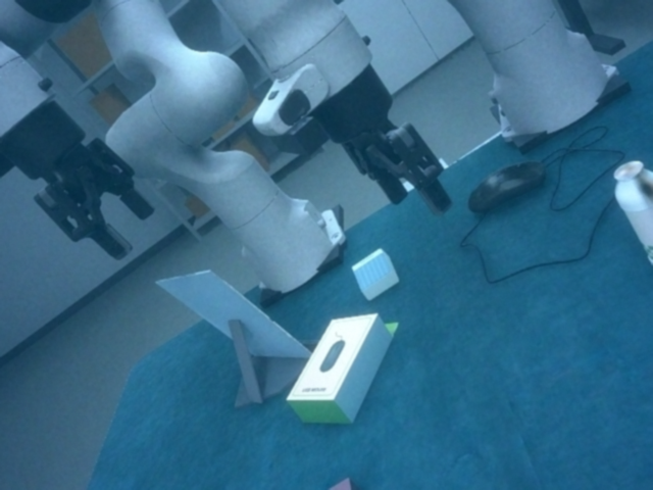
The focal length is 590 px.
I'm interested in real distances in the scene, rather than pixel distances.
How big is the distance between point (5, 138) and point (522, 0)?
2.146 feet

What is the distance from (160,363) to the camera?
115.1 centimetres

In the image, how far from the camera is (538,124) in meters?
0.872

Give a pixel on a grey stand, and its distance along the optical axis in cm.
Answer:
(261, 340), 84.7 cm

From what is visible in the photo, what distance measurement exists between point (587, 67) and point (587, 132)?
0.098 m

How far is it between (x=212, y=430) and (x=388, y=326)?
0.989 ft

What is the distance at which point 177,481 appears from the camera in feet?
2.631

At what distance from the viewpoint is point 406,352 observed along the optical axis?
0.706 meters

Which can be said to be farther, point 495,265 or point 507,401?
point 495,265

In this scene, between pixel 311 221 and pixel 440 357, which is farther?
pixel 311 221

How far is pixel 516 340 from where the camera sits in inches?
23.98

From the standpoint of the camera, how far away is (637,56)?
90.4 cm

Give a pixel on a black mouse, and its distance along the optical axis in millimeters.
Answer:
(507, 185), 794 millimeters

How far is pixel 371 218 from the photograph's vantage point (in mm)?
1054

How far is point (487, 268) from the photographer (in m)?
0.732

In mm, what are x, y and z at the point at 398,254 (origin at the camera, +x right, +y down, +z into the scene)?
(110, 15, 897)

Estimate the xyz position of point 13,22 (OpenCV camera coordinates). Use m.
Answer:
(-0.317, -0.225, 0.597)

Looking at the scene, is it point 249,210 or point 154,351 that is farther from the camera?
point 154,351

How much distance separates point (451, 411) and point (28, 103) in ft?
1.680
